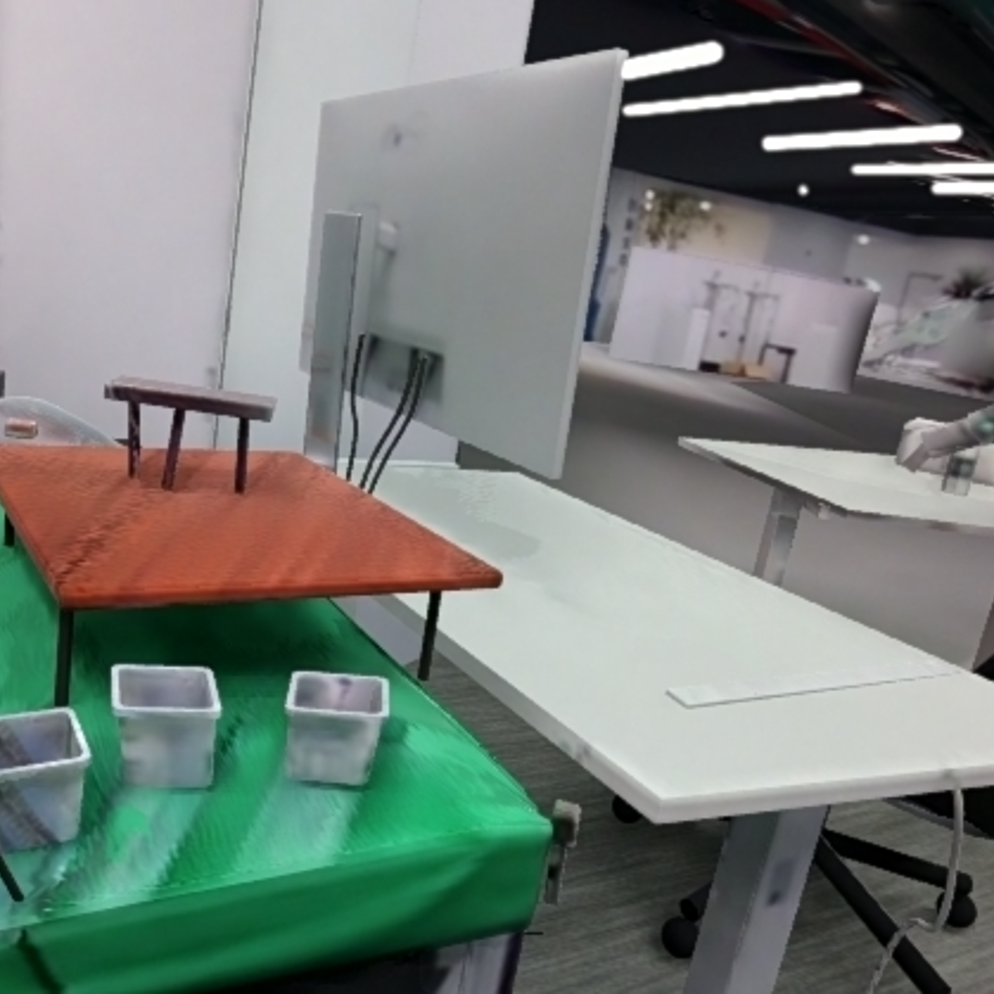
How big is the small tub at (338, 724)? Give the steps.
Physical size ~ 6.0 cm
Edge pixels: (331, 782), (339, 673)
Size in pixels = sqrt((339 - 331)**2 + (782 - 673)**2) = 109 px
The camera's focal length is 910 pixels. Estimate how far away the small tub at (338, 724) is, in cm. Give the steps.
Distance = focal length * physical size / size in pixels = 910 * 6.0 / 109 = 50.1 cm
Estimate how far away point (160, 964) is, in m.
0.410
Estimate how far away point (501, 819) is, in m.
0.499
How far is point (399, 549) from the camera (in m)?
0.643
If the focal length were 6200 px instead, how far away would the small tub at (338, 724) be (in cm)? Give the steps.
Distance = focal length * physical size / size in pixels = 6200 * 6.0 / 109 = 341.3 cm
